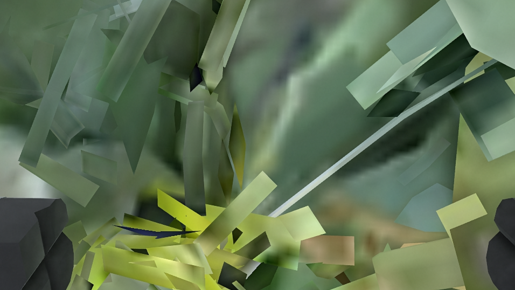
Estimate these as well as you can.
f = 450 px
Is the spot at (456, 165) right of the gripper or left of it?

right

Distance the end effector must still advance to draw level with the spot at (471, 289)?

~23 mm

how much to move the arm left or right and up or down so it lines up with the spot at (471, 289)

53 mm to the right, 32 mm down

Determine whether the spot at (484, 177) is within 200 mm of the end-effector fingertips. (yes/no)

yes

Would moving the gripper 59 mm in its pointing direction leave it still before the spot at (456, 165)? (yes/no)

no

